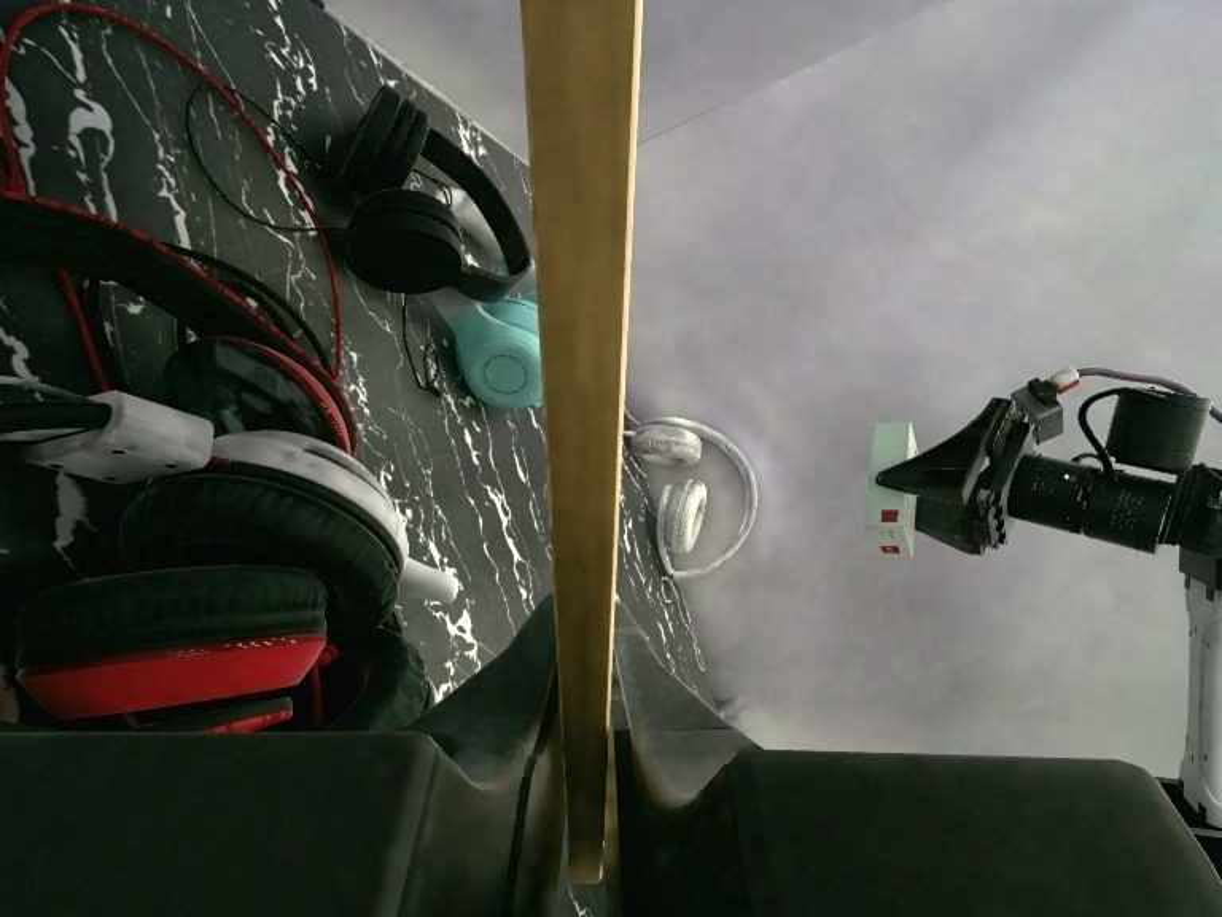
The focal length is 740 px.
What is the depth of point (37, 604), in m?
0.211
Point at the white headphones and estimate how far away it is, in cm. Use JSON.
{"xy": [683, 530], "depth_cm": 86.5}
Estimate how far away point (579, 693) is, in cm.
7.7
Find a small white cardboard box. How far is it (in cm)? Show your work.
Location: (888, 443)
Endpoints: (887, 557), (895, 422)
Span in pixels = sqrt((895 - 887)^2 + (557 - 422)^2) = 135 px
Physical span ≈ 12.6 cm
Distance = focal length * physical span / span in pixels = 740 * 12.6 / 135 = 69.1 cm
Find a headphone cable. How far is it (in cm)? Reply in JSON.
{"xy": [263, 288], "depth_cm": 38.3}
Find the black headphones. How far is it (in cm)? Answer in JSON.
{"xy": [416, 242], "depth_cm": 45.6}
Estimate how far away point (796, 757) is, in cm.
3.3
